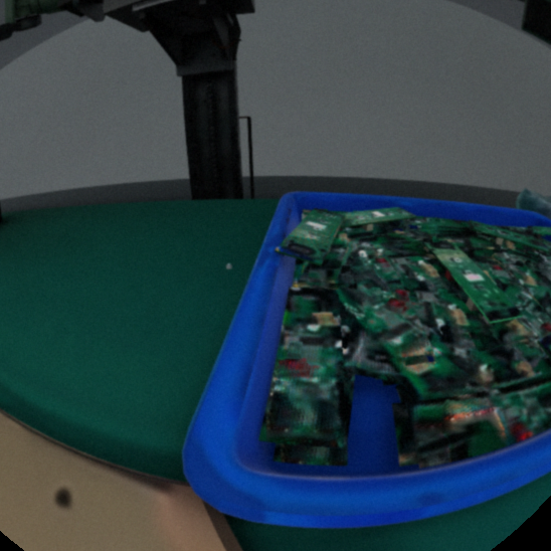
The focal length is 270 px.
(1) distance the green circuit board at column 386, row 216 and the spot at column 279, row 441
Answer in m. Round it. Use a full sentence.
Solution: Going straight from the green circuit board at column 386, row 216 to the spot at column 279, row 441 covers 0.19 m.
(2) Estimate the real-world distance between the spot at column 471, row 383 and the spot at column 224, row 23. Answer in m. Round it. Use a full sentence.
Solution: In the real scene, the spot at column 471, row 383 and the spot at column 224, row 23 are separated by 0.68 m, point to point.
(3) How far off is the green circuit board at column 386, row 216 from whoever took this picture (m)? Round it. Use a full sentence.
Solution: From where the picture was taken, the green circuit board at column 386, row 216 is about 0.21 m away.
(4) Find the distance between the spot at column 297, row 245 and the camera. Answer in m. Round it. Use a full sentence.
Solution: Along the camera's viewing axis, the spot at column 297, row 245 is 0.15 m out.
